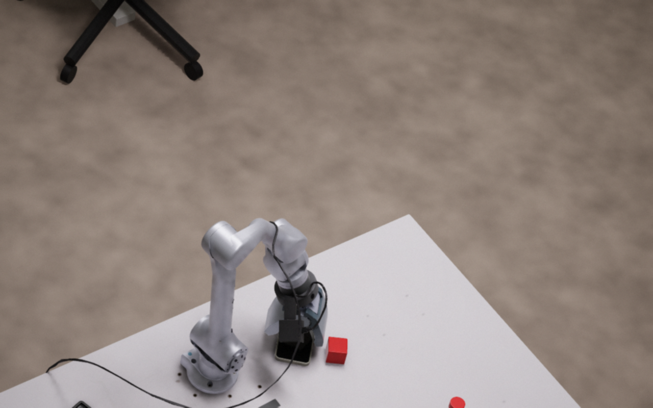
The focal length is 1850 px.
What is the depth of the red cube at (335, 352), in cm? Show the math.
True size ≈ 5.5 cm
Edge pixels: (335, 363), (337, 337)
Size in pixels = √((337 - 335)² + (363 - 337)²) = 26 px
Depth = focal length · true size / size in pixels = 1850 · 5.5 / 26 = 391.3 cm
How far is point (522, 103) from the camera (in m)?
5.58
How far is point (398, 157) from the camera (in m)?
5.35
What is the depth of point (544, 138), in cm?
549.4
